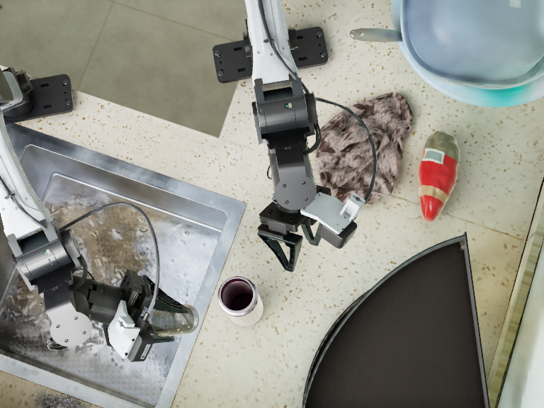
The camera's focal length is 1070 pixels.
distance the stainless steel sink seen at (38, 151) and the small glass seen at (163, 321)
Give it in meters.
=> 0.49 m
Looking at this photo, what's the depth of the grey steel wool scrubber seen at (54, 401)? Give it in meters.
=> 1.78 m
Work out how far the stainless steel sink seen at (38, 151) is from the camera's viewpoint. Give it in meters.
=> 1.94 m
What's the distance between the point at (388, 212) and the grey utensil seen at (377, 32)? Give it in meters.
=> 0.31 m
